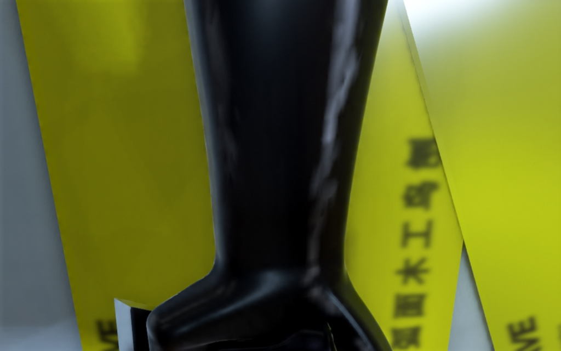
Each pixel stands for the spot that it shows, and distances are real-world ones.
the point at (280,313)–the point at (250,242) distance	0.01 m
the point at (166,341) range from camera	0.09 m
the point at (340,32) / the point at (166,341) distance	0.05 m
